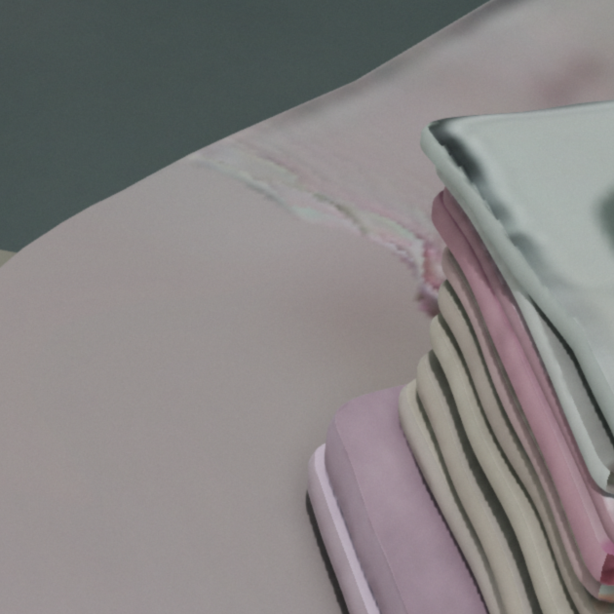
Compared with point (291, 358), is point (497, 426) closer to the camera?
Yes.
How far apart are point (379, 8) and point (497, 426) in real space, point to point?
Looks like 1.335 m.
Is distance camera to point (600, 183) smaller than 2.1 m?
Yes.
Can you tell me whether point (470, 394) or point (19, 46) is closer to the camera?
point (470, 394)
Give me the direct distance from point (291, 358) to point (600, 183).
About 0.209 m.
how far away is point (379, 8) from the camera in this shot
That's 2.293 m.
